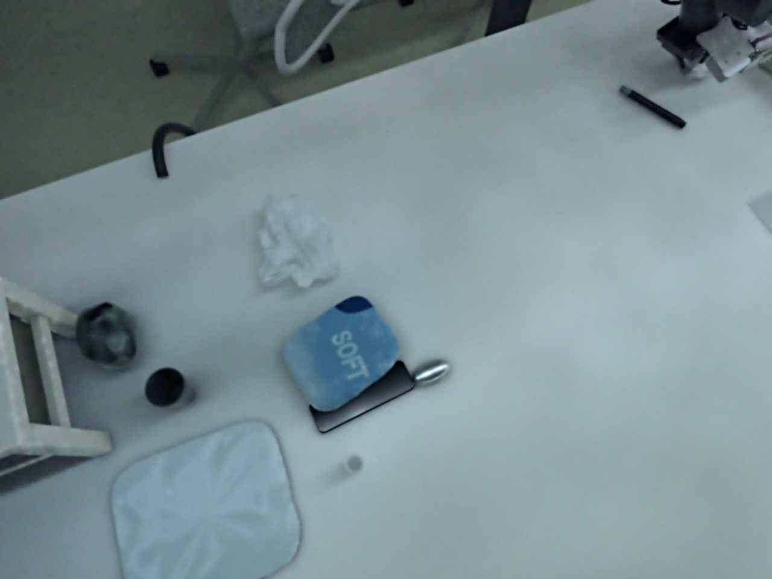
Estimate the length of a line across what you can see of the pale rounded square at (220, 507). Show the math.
Actual size ≈ 22.2 cm
Opposite edges: (115, 534), (289, 490)
Apparent size = √((289 - 115)² + (534 - 490)²) = 179 px
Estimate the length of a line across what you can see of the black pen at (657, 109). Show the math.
Actual size ≈ 10.4 cm
Opposite edges: (629, 93), (684, 126)
Apparent size = √((684 - 629)² + (126 - 93)²) = 64 px
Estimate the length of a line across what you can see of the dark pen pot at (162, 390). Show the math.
Actual size ≈ 4.9 cm
Opposite edges: (170, 367), (170, 407)
Apparent size = 407 - 367 = 40 px
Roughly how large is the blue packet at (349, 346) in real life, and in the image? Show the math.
Actual size ≈ 14.2 cm
Opposite edges: (297, 382), (386, 323)
Apparent size = √((386 - 297)² + (382 - 323)²) = 107 px
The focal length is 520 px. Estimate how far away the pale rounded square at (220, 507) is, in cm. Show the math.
Distance from the camera = focal length × actual size / apparent size = 520 × 22.2 / 179 = 64.5 cm
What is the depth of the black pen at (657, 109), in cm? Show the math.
Distance from the camera = focal length × actual size / apparent size = 520 × 10.4 / 64 = 84.5 cm
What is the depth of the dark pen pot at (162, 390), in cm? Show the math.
Distance from the camera = focal length × actual size / apparent size = 520 × 4.9 / 40 = 63.7 cm
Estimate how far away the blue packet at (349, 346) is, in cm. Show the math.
Distance from the camera = focal length × actual size / apparent size = 520 × 14.2 / 107 = 69.0 cm
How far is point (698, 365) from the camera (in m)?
0.75
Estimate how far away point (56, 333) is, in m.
0.74
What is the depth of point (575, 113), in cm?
88.3
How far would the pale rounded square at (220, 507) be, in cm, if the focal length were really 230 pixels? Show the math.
Distance from the camera = focal length × actual size / apparent size = 230 × 22.2 / 179 = 28.5 cm
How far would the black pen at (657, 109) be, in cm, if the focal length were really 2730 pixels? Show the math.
Distance from the camera = focal length × actual size / apparent size = 2730 × 10.4 / 64 = 443.6 cm
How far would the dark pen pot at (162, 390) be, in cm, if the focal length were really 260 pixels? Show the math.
Distance from the camera = focal length × actual size / apparent size = 260 × 4.9 / 40 = 31.9 cm
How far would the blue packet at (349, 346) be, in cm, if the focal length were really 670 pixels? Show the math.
Distance from the camera = focal length × actual size / apparent size = 670 × 14.2 / 107 = 88.9 cm
